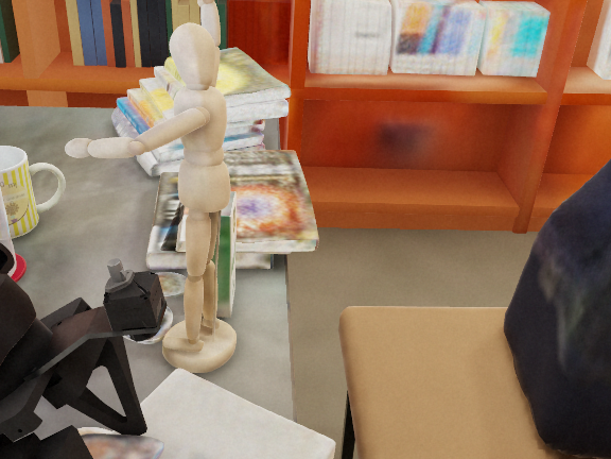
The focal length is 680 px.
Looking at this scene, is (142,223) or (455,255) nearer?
(142,223)

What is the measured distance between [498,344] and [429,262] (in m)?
1.032

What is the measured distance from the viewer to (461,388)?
1.090 meters

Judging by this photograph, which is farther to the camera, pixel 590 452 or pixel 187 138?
pixel 590 452

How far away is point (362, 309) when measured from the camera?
49.23 inches

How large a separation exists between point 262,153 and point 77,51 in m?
1.323

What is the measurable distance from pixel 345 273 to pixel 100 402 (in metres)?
1.702

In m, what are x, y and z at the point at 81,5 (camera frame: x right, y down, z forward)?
(-0.664, -0.661, 1.993)

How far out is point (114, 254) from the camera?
2.734 feet

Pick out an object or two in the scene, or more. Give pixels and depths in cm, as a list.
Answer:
- book [229, 143]: 104.7 cm

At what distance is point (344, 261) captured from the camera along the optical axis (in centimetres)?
219.2

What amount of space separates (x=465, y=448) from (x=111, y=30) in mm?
1614

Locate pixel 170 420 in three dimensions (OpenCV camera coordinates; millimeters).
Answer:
(-102, 144, 509)

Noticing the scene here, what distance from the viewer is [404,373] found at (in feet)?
3.648

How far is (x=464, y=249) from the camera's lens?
7.526 ft

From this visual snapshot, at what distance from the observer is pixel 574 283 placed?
0.974 meters

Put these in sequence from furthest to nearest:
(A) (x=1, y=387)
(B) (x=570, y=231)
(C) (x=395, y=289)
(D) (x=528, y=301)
(C) (x=395, y=289) > (D) (x=528, y=301) > (B) (x=570, y=231) > (A) (x=1, y=387)

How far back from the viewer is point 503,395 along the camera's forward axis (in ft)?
3.544
